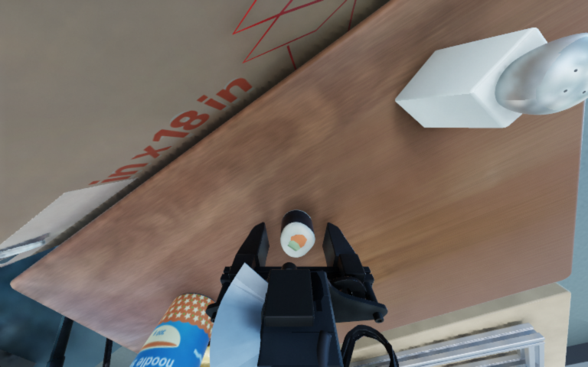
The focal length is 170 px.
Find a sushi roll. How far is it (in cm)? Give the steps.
Location: (298, 227)
Endpoints: (297, 210), (297, 257)
Apparent size = 257 - 210 = 47 px
Actual size: about 4.1 cm
Depth = focal length * actual size / apparent size = 170 * 4.1 / 47 = 14.8 cm
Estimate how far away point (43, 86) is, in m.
0.06
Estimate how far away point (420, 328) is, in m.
0.29
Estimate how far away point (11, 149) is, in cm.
7.3
